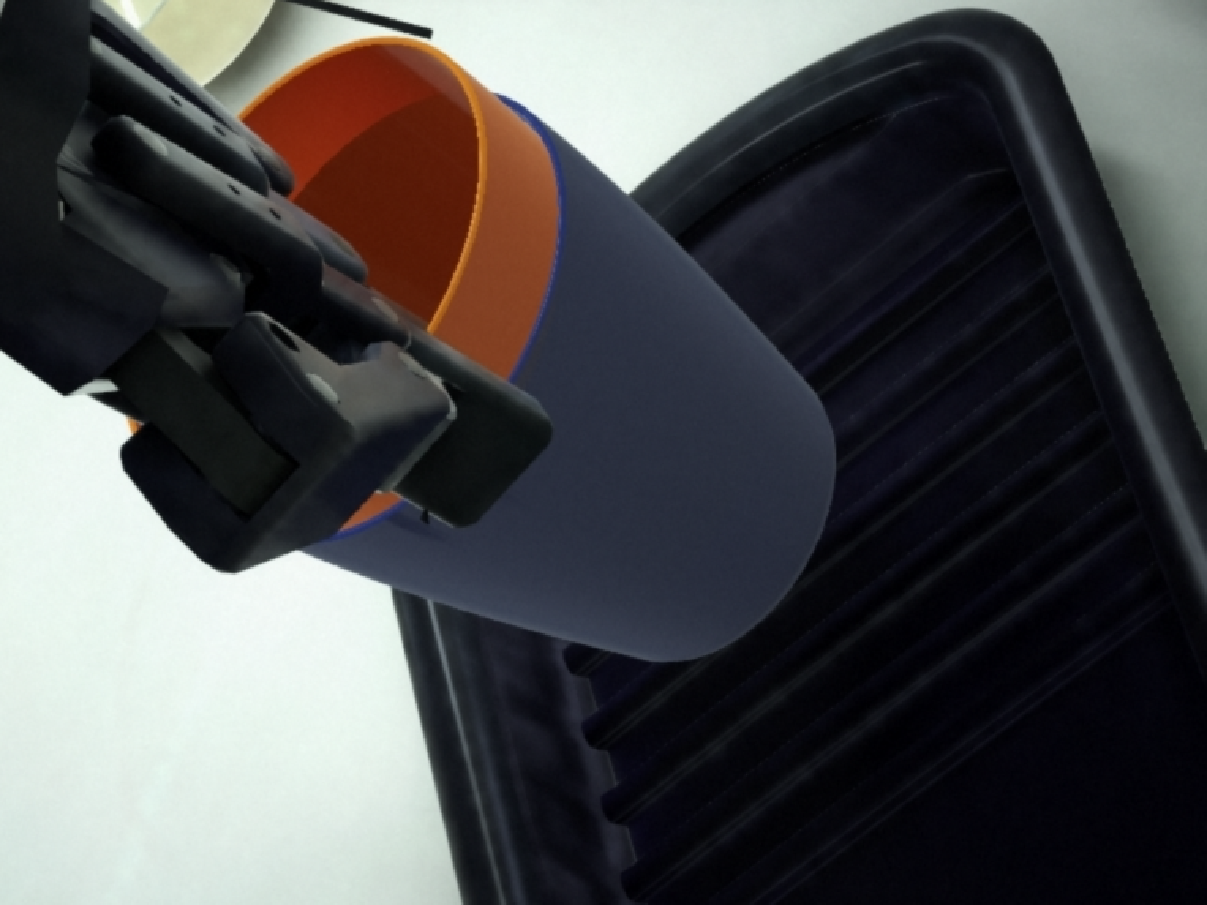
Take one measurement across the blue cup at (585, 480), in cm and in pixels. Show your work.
True size: about 6.4 cm
Opposite edges: (523, 627), (683, 249)
Size in the image = sqrt((683 - 523)^2 + (627 - 249)^2) = 410 px
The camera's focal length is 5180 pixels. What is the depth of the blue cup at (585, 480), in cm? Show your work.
Depth = focal length * true size / size in the image = 5180 * 6.4 / 410 = 80.9 cm
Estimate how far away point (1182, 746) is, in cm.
79.1
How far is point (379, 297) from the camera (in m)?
0.740
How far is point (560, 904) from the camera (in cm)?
85.2
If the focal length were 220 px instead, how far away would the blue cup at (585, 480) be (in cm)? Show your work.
Depth = focal length * true size / size in the image = 220 * 6.4 / 410 = 3.4 cm
